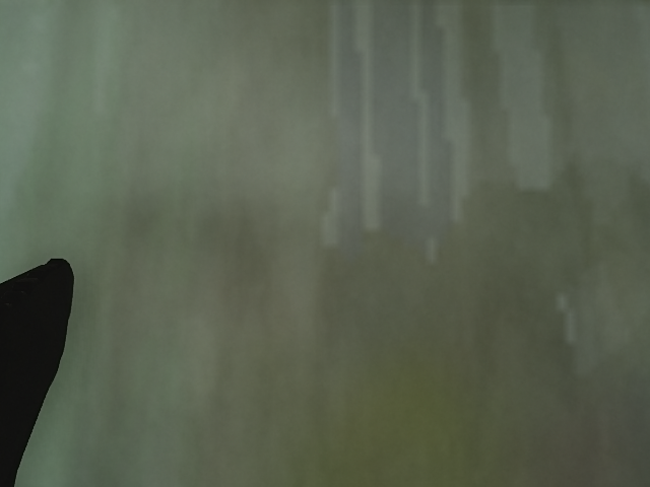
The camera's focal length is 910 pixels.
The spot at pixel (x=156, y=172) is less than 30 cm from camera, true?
Yes
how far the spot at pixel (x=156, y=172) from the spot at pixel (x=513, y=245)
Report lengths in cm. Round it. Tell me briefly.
Straight line: 5 cm.
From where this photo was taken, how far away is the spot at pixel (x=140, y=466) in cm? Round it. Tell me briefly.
About 12 cm from the camera.
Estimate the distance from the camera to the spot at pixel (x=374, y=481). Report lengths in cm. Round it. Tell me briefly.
That's 11 cm.
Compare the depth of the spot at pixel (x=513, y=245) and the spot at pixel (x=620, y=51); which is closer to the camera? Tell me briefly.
I'd say the spot at pixel (x=513, y=245).
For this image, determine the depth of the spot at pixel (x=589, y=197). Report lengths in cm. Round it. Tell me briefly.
13 cm from the camera.
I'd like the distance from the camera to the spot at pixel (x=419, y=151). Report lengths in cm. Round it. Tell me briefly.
I'd estimate 13 cm.
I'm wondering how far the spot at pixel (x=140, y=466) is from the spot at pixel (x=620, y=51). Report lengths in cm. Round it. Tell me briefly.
I get 10 cm.
